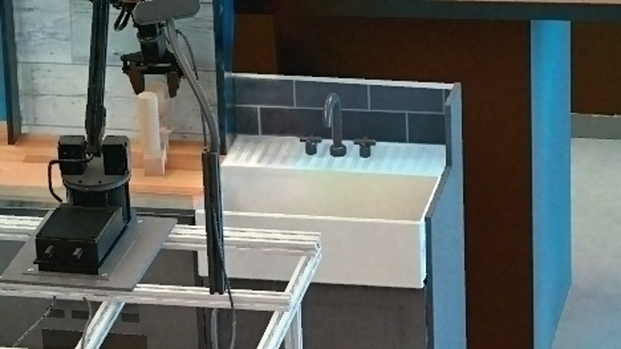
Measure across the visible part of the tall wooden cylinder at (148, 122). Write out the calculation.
Physical size ≈ 9.7 cm
Opposite edges: (147, 91), (151, 154)
Size in the image = √((151 - 147)² + (154 - 91)²) = 63 px
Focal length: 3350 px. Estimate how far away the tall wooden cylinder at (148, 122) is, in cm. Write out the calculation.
Depth = focal length · physical size / size in the image = 3350 · 9.7 / 63 = 515.8 cm
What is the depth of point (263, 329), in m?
5.02
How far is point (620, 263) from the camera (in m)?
5.97
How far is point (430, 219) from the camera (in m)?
4.88
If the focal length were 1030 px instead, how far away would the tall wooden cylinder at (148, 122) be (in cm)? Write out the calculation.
Depth = focal length · physical size / size in the image = 1030 · 9.7 / 63 = 158.6 cm
